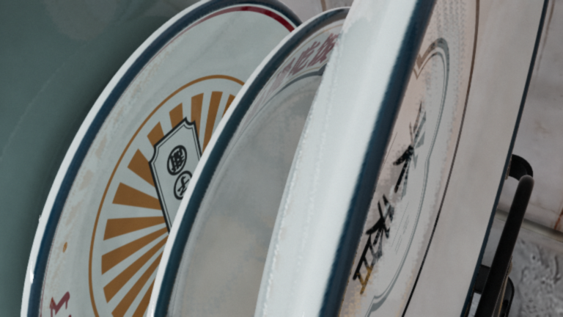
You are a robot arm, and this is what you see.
The point at [411, 291] is it farther from camera than the point at [333, 298]?
a. No b. Yes

b

What is the distance between the camera and the point at [111, 96]?
a. 315 mm b. 172 mm

b

What is the distance between the camera and the point at [402, 167]?
a. 156 mm b. 660 mm c. 321 mm

a

Estimate how far from the lens the point at [155, 158] is.
a. 227 mm b. 125 mm

a

Find the distance between the point at [37, 19] and the camera.
a. 184 mm b. 368 mm

a

